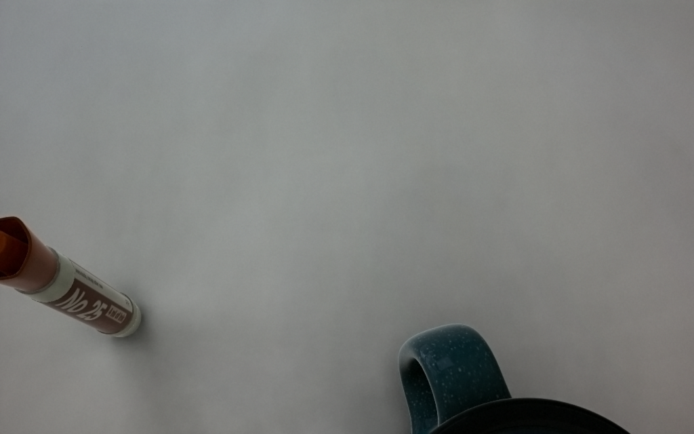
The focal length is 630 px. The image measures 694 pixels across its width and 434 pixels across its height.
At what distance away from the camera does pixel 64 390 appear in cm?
28.4

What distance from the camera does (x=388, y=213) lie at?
0.318 metres

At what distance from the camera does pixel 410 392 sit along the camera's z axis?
10.70 inches

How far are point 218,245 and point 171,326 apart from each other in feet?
0.145

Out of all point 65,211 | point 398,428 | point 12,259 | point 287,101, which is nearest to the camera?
point 12,259

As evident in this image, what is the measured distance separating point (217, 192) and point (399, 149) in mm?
97

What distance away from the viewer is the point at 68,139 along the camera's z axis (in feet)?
1.063

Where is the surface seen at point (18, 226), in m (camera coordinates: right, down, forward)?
(-0.099, 0.003, 0.188)

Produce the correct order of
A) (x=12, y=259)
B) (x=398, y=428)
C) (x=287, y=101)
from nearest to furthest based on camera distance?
(x=12, y=259)
(x=398, y=428)
(x=287, y=101)

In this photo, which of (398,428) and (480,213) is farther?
(480,213)

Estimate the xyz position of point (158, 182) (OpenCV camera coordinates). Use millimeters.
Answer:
(-96, -18, 318)

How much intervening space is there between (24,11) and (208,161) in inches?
5.49

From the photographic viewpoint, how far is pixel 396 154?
329 mm

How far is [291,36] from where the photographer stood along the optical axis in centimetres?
35.0

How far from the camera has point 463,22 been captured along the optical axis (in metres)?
0.357

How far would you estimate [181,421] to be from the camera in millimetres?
282

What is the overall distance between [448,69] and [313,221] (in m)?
0.116

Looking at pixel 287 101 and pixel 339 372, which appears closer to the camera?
pixel 339 372

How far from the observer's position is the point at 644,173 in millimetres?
332

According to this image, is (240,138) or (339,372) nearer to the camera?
(339,372)

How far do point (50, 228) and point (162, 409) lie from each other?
0.106 metres

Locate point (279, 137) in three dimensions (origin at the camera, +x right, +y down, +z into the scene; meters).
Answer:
(-0.035, -0.042, 0.329)

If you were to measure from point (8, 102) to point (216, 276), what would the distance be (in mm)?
147
